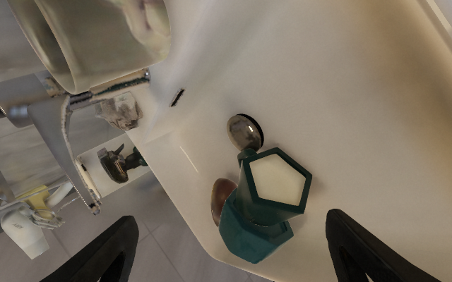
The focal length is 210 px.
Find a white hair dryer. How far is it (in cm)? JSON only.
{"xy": [32, 240], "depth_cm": 66.8}
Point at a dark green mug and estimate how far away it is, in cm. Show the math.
Position in the image: (272, 182)
Opposite edges: (272, 225), (275, 147)
Apparent size = sqrt((275 - 272)^2 + (225 - 147)^2) = 78 px
Physical size: about 10.4 cm
Distance = focal length * physical size / apparent size = 210 * 10.4 / 78 = 28.0 cm
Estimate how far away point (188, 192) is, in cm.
48.7
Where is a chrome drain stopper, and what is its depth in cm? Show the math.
Position in the image: (237, 133)
Opposite edges: (228, 119), (259, 150)
Apparent size = sqrt((259 - 228)^2 + (150 - 119)^2) = 44 px
Physical size: about 6.6 cm
Distance = focal length * physical size / apparent size = 210 * 6.6 / 44 = 31.5 cm
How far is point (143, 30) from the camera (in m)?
0.17
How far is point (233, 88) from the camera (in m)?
0.30
